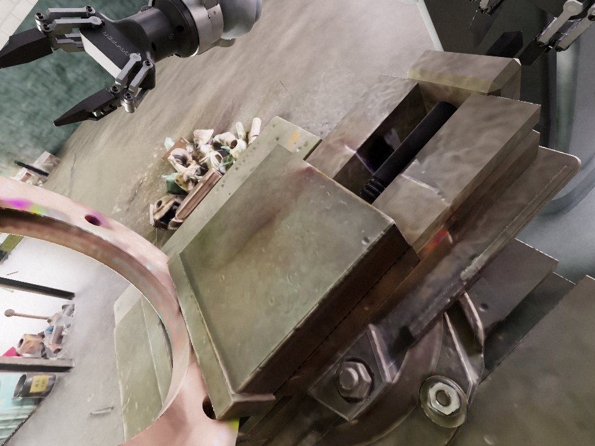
The range from the camera to the silver nut at (440, 385) is 219 mm.
Ranking the spot at (449, 313) and the metal washer at (427, 411) by depth, the farther comes out as the spot at (449, 313).
Of the spot at (521, 224) and the spot at (153, 30), the one farther from the camera is the spot at (153, 30).
The spot at (157, 275) appears at a camera distance of 255 mm.
The camera is separated from the spot at (274, 339) by 177 mm.
The camera is separated from the spot at (54, 230) by 221 mm.
The range from the camera to the spot at (429, 380) is 235 mm.
